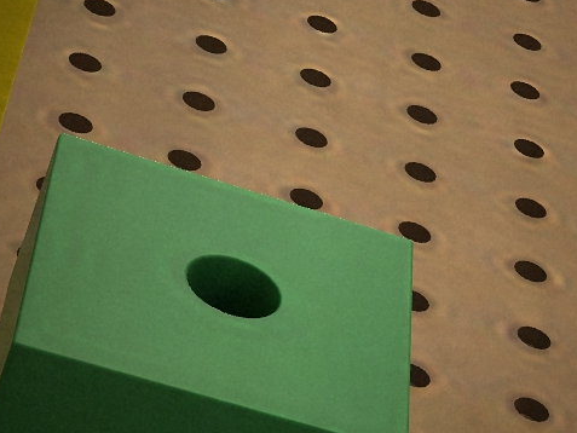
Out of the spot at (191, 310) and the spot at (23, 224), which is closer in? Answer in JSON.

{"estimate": "spot at (191, 310)"}

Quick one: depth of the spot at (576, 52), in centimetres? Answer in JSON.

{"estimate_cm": 68.9}

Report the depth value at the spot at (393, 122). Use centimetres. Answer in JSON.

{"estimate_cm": 63.2}

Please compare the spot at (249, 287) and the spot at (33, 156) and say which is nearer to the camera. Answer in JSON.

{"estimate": "spot at (249, 287)"}

